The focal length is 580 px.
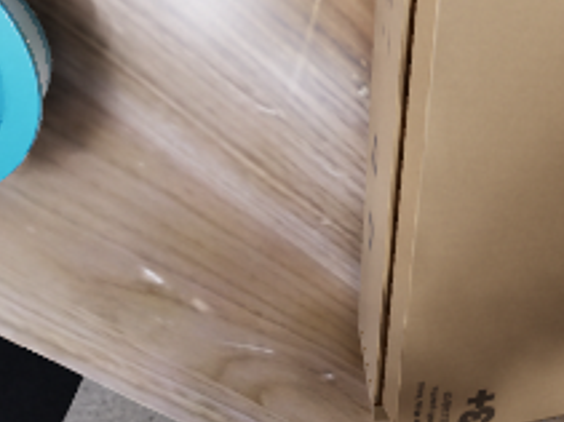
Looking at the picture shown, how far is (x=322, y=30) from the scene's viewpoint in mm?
217

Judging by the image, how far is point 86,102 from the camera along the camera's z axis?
0.23 metres

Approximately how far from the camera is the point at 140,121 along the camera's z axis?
0.23 meters

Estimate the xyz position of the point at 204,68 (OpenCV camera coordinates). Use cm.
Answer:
(-2.5, -4.9, 22.4)

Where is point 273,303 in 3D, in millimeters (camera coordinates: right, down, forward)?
(-2, 41, 263)

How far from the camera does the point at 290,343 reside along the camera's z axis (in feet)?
0.89

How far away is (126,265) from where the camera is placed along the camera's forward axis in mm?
257

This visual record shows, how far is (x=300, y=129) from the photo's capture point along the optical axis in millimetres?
231

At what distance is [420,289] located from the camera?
0.15 meters

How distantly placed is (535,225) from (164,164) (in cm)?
14.3

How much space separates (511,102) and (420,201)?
0.03m

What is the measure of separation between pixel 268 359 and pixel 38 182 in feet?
0.38

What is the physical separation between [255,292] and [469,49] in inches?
6.25

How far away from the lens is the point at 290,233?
0.818ft

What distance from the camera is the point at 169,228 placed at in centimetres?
25.0

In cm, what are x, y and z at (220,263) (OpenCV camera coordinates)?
(-2.3, 2.2, 25.6)
